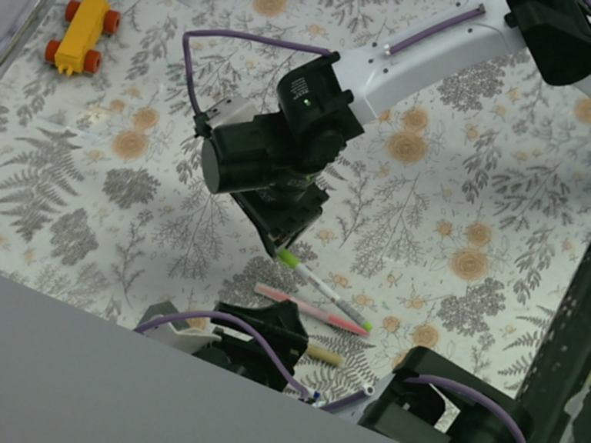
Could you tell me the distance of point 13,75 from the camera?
8.280ft

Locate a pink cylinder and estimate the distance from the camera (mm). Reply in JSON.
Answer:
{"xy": [281, 298], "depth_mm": 2337}

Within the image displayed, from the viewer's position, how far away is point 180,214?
2412 mm

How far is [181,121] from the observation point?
248.6 centimetres

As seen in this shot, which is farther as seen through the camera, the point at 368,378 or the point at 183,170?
the point at 183,170

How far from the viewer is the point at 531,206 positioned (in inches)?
95.30

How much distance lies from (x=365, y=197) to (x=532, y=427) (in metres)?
0.654

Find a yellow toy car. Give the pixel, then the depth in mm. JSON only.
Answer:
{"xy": [77, 13], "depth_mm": 2535}

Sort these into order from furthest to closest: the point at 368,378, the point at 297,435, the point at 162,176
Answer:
the point at 162,176 → the point at 368,378 → the point at 297,435

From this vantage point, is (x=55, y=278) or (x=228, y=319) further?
(x=55, y=278)

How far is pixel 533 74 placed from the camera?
99.55 inches

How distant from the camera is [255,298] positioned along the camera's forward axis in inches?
92.49

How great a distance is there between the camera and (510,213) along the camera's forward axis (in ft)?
7.924

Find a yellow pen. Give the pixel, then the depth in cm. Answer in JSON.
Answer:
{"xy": [330, 355], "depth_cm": 229.4}

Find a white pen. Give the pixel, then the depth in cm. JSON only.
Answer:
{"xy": [316, 282], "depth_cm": 230.3}

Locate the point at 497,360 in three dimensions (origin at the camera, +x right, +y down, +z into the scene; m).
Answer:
(0.216, 0.148, 2.306)

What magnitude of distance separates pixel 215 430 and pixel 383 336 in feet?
3.464

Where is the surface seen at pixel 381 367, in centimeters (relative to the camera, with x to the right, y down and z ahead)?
(9.1, 15.5, 230.0)

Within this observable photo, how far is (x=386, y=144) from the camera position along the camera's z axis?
8.099 ft

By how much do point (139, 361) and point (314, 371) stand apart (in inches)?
41.50

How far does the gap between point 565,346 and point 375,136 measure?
0.343 metres
